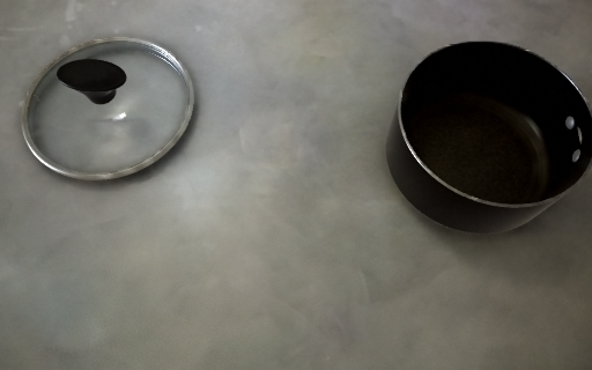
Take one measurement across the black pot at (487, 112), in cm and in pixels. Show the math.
Actual span ≈ 17.6 cm
Opposite edges: (488, 40), (488, 233)
Span in pixels = 233 - 40 = 193 px
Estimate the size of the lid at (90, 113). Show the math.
Actual span ≈ 16.9 cm
Opposite edges: (24, 136), (190, 80)
Span in pixels = √((190 - 24)² + (136 - 80)²) = 175 px
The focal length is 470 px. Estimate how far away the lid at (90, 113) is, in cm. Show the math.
Depth = focal length · actual span / span in pixels = 470 · 16.9 / 175 = 45.4 cm
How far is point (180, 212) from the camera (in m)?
0.44
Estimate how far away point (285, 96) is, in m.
0.49
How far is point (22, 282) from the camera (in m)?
0.41
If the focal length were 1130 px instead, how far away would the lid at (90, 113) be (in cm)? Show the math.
Depth = focal length · actual span / span in pixels = 1130 · 16.9 / 175 = 109.1 cm
